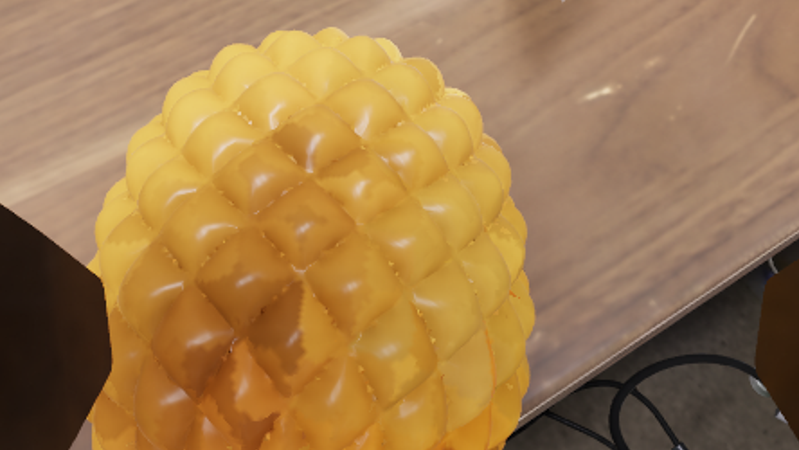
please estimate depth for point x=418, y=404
~14.0 centimeters

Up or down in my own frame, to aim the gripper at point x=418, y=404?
down

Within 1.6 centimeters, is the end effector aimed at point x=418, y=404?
no

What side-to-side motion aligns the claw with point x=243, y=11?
left: 5.1 centimeters

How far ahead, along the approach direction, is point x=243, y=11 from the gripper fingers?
~16.9 centimeters

